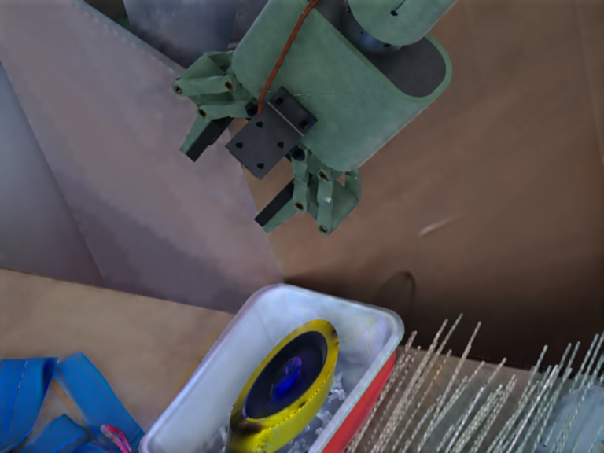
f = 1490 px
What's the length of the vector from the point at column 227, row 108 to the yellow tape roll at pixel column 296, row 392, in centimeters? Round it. 20 centimetres
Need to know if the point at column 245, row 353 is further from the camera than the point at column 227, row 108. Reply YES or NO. YES
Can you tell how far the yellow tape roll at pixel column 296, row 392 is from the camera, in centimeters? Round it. 95 centimetres
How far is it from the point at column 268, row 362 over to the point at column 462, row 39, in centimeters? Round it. 26 centimetres
